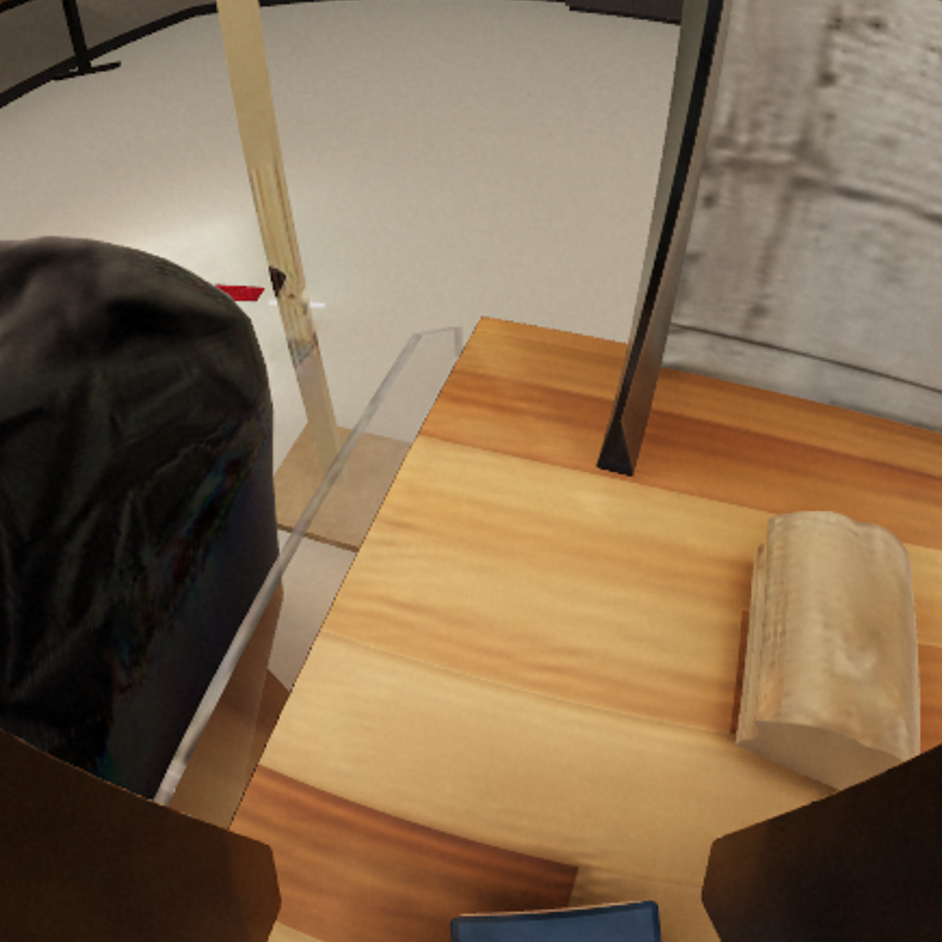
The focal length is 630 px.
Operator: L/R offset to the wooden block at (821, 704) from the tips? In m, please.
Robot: 0.056 metres to the right.
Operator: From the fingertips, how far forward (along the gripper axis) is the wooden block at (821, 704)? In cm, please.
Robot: About 1.9 centimetres.
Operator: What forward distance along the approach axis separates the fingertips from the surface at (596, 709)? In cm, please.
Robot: About 4.6 centimetres.
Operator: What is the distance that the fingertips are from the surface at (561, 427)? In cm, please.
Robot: About 11.7 centimetres.
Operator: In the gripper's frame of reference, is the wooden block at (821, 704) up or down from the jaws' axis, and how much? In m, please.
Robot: 0.015 metres up.
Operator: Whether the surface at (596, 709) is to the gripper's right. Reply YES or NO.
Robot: YES.
